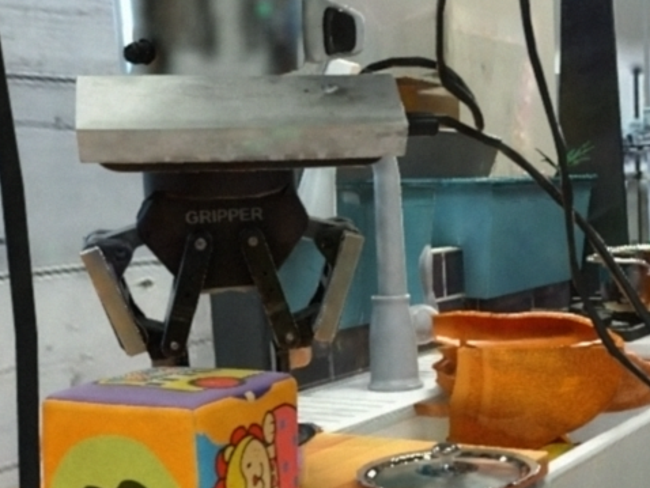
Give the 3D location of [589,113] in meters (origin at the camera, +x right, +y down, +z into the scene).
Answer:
(0.312, -0.154, 1.306)

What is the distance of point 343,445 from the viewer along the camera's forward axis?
0.70 m

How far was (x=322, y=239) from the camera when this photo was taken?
0.56 metres

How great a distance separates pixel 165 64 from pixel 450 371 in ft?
1.32

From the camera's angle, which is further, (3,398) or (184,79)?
(3,398)

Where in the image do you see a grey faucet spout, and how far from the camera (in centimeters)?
[392, 268], 88.2 centimeters

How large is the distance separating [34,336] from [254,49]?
0.34 metres

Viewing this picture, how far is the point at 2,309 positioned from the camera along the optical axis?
63.8cm

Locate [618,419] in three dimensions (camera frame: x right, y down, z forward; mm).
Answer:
(259, 154, 953)

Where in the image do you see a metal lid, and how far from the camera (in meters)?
(448,465), 0.592 meters

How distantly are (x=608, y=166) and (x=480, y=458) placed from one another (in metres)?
0.74

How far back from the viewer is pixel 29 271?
18.1cm

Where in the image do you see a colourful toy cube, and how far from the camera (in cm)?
(143, 449), 44.2 cm

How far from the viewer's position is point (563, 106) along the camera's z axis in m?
1.32

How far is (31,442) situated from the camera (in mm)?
186

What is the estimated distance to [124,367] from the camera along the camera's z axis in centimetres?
70.8

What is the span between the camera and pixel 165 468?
1.438ft

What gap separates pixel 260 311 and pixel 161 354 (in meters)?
0.18
